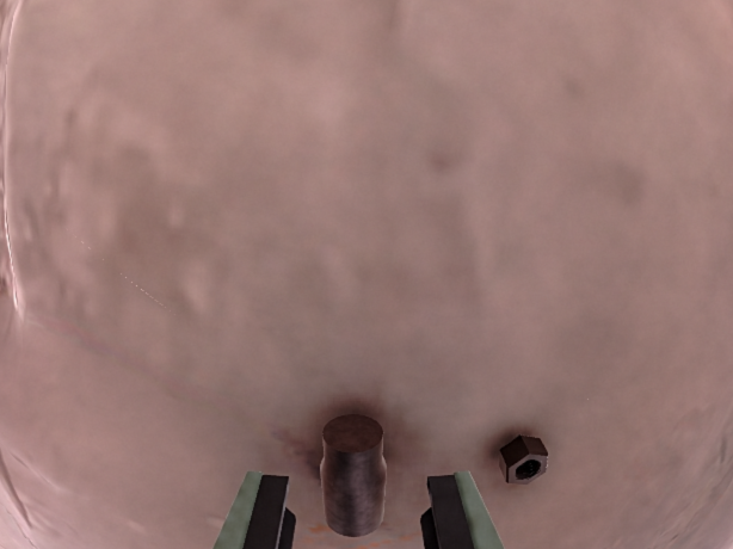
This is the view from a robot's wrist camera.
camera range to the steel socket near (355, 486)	4 inches.
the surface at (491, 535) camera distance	3 inches.
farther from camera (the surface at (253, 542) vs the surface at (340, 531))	The surface at (340, 531).
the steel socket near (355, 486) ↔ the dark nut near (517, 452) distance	2 inches.
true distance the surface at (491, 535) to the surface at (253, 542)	2 inches.
